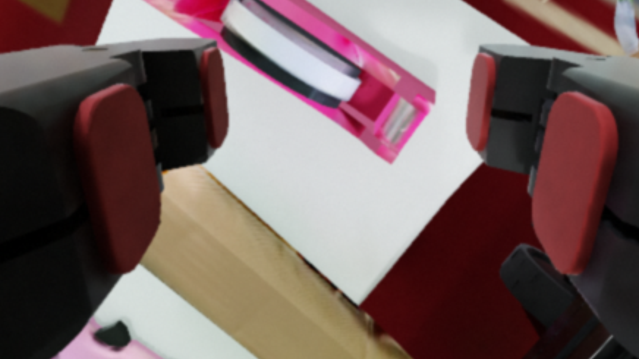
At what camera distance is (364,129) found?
254mm

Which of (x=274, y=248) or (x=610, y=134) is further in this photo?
(x=274, y=248)

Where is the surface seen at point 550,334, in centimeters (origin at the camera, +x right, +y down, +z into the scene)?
(19.6, 13.1, 32.6)

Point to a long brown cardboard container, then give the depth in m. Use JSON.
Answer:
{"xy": [236, 282], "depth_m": 0.316}

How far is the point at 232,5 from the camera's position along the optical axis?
211 mm

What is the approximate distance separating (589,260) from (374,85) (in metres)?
0.230

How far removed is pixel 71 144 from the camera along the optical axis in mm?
67

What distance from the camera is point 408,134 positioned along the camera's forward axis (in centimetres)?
23.3

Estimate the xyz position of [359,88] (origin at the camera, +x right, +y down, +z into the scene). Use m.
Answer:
(0.030, -0.066, 0.285)

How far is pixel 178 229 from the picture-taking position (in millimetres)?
308

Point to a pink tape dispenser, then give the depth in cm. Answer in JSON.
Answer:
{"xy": [334, 63], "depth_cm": 20.9}

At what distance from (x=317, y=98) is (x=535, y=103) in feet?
0.401

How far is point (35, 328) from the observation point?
0.066 m

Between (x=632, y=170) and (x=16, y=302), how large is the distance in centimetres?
9.3

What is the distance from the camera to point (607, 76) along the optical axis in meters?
0.073

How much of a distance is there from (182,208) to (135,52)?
0.684ft

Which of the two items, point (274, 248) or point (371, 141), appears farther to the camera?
point (274, 248)

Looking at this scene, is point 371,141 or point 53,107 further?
point 371,141

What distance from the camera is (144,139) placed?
90 mm
